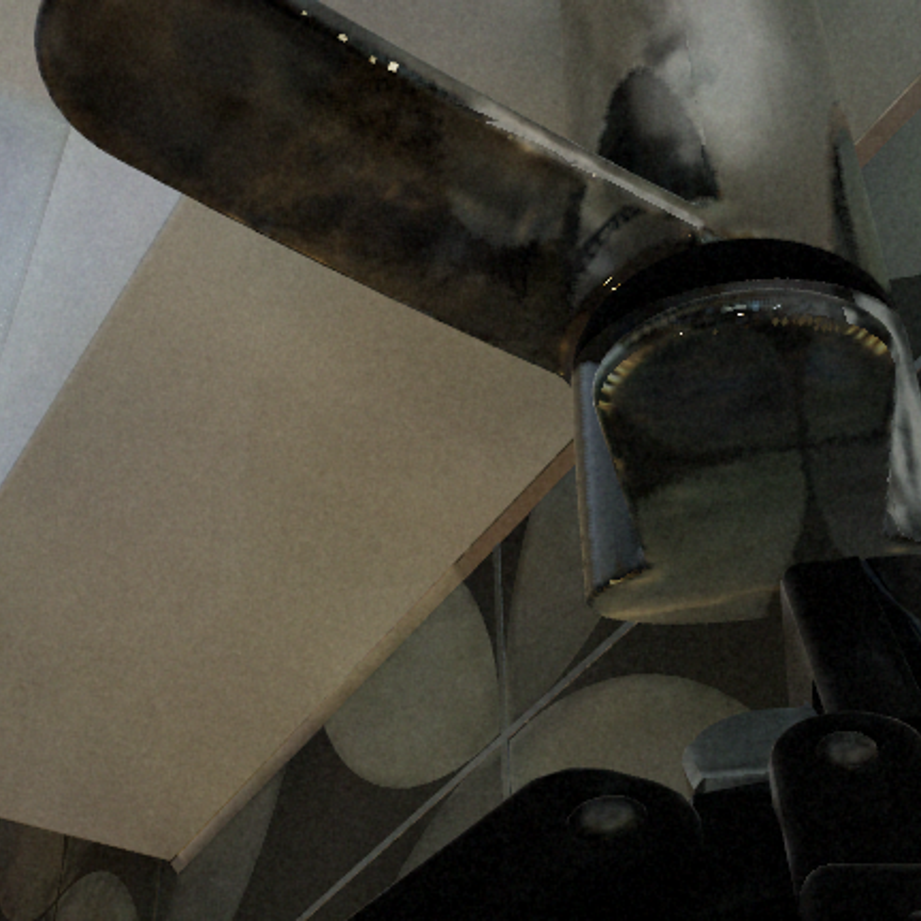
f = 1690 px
pixel <337, 440> offset left or right of the gripper:
Left by 7.7 cm
pixel <919, 118> offset from the fingertips along pointing direction:
21.0 cm
fingertip plane to pixel <574, 661>:
21.7 cm
in-plane offset from the gripper axis to pixel <574, 661>:
Left by 1.8 cm, then down by 10.2 cm
